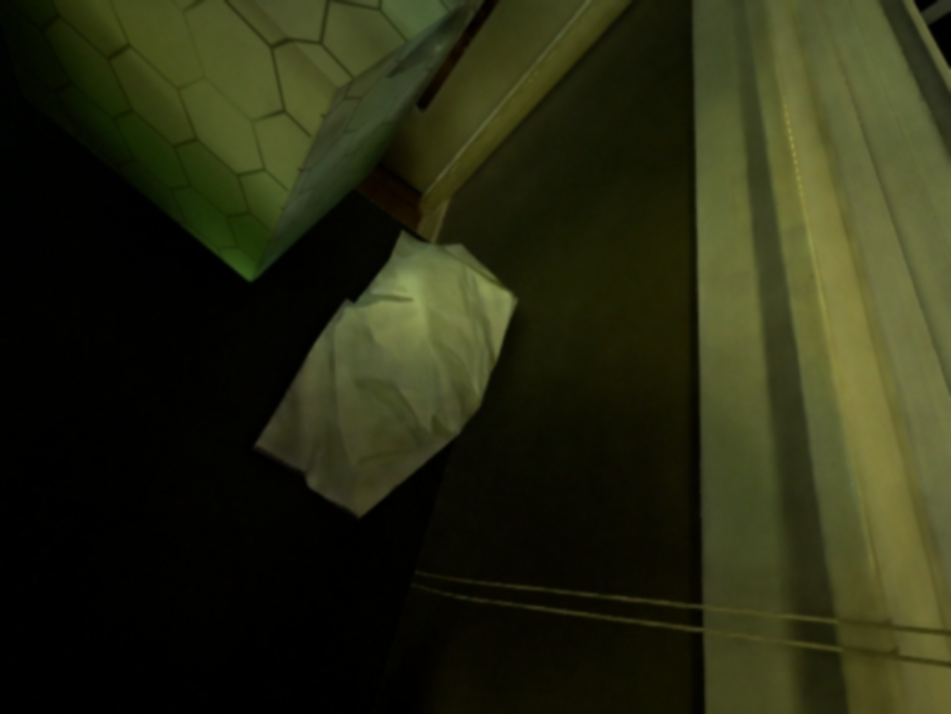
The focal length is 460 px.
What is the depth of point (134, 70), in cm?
14.7
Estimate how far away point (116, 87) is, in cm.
15.7
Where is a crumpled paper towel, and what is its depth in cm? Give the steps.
Position in the image: (440, 330)
Edge pixels: (326, 326), (466, 422)
Size in the image = sqrt((466 - 326)^2 + (422 - 326)^2) = 170 px
True size: about 10.7 cm
Distance from the camera = focal length * true size / size in the image = 460 * 10.7 / 170 = 29.0 cm
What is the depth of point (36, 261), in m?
0.200
